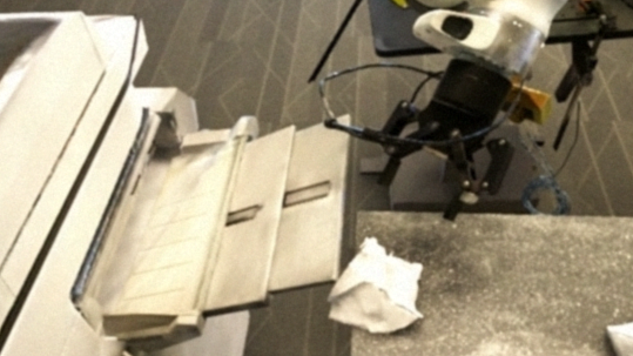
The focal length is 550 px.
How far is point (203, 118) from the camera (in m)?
2.325
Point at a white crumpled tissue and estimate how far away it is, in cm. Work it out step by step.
Pixel: (364, 303)
Edges: (343, 273), (420, 317)
Apparent size = √((420 - 343)² + (317 - 273)²) = 89 px
Real size ≈ 10.2 cm
Distance = focal length × real size / apparent size = 550 × 10.2 / 89 = 63.0 cm
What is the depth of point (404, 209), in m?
1.771
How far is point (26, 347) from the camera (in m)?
0.569
